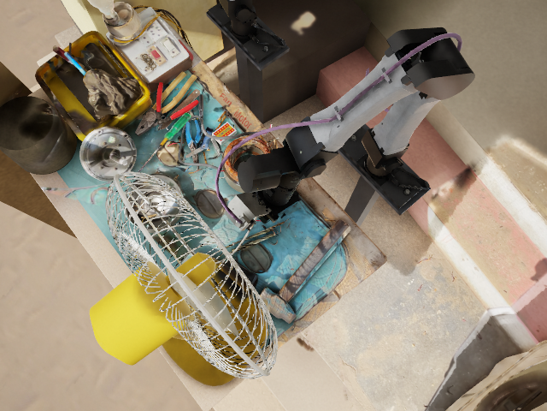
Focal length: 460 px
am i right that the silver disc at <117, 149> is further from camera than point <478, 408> No.
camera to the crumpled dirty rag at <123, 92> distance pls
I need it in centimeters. Around 106.7 cm.
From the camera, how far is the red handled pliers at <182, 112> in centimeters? Around 111.4 cm.
